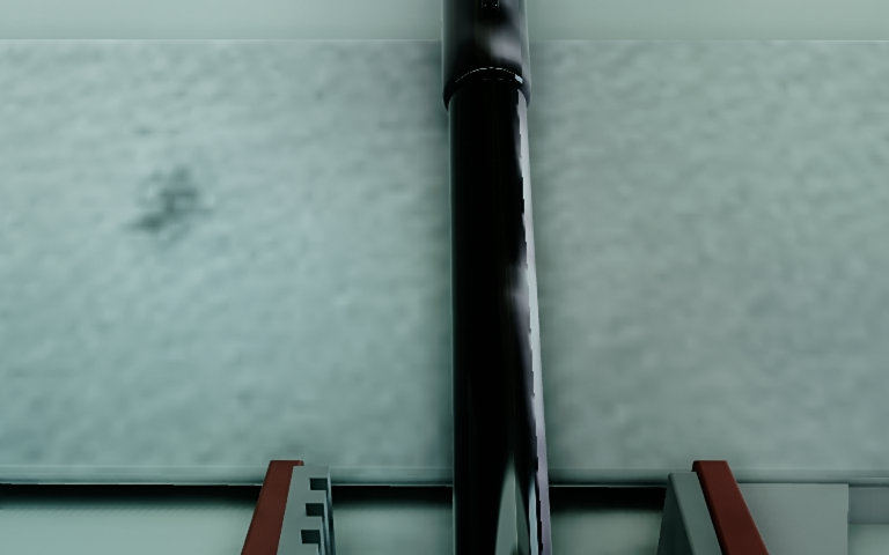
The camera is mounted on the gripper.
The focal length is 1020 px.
(1) Estimate the left/right move needed to align the gripper with the surface at (886, 69).
Solution: 6.1 centimeters right to line up with the surface at (886, 69).
(2) How much more must the gripper move forward for its fingers to be level with the black cylinder?
Solution: 0.7 centimeters in the pointing direction.
(3) How much lateral travel brings the tool tip in line with the surface at (257, 303)?
Solution: About 3.1 centimeters left.
(4) If the end effector travels 5 centimeters straight along where it's pointed, does it stop short of the surface at (257, 303)? (Y/N)
Solution: N.
